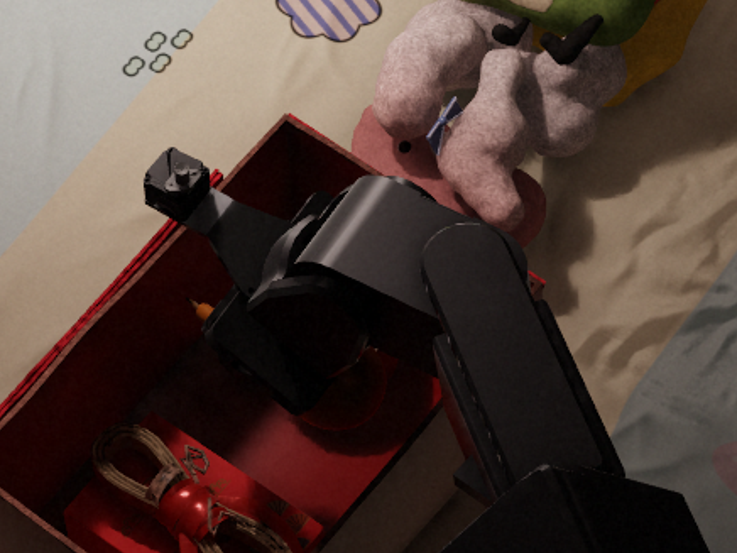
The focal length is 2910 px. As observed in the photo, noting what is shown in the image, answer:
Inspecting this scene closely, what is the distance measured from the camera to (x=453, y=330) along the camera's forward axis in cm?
132.4

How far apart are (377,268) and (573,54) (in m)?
0.357

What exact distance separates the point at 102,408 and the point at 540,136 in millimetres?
305

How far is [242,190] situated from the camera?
1.607 metres

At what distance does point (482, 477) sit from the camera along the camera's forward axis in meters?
1.318

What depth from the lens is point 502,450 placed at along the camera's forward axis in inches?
50.63

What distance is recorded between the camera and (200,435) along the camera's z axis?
1.642m

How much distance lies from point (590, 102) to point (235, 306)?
334 mm

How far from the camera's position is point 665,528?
1.270 metres

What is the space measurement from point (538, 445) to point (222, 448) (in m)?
0.387

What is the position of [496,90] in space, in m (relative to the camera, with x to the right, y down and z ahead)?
(0.073, -0.106, 1.665)

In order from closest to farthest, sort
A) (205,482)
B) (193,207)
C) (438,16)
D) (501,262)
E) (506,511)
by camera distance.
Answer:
(506,511) → (501,262) → (193,207) → (205,482) → (438,16)

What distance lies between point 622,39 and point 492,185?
0.403ft

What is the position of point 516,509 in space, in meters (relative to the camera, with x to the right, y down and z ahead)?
(0.063, 0.100, 1.246)

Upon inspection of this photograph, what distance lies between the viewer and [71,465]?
5.314 feet

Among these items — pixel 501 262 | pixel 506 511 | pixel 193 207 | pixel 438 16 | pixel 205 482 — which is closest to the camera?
pixel 506 511

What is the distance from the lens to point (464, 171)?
1653 mm

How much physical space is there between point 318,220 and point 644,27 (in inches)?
14.89

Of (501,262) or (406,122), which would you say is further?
(406,122)

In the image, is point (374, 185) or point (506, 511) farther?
point (374, 185)

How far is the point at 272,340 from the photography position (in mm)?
1459

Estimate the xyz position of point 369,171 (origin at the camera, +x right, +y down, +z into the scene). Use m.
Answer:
(0.000, -0.057, 1.588)

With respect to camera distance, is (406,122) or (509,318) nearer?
(509,318)
